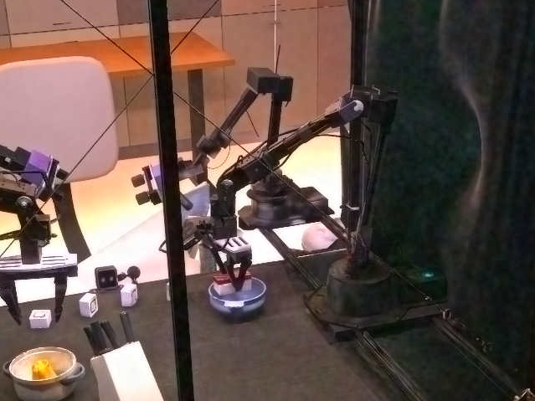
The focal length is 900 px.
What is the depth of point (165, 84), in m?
1.098
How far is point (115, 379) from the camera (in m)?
1.492
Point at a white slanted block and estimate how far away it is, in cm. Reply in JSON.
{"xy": [133, 397], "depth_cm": 150.2}
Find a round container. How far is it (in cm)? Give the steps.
Pixel: (59, 384)
Opposite edges: (15, 391), (75, 357)
Apparent span = sqrt((75 - 15)^2 + (391 - 357)^2) = 69 px
Physical span ≈ 12.0 cm
Distance = focal length * physical span / apparent span = 900 * 12.0 / 69 = 156.5 cm
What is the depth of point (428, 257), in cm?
192.9
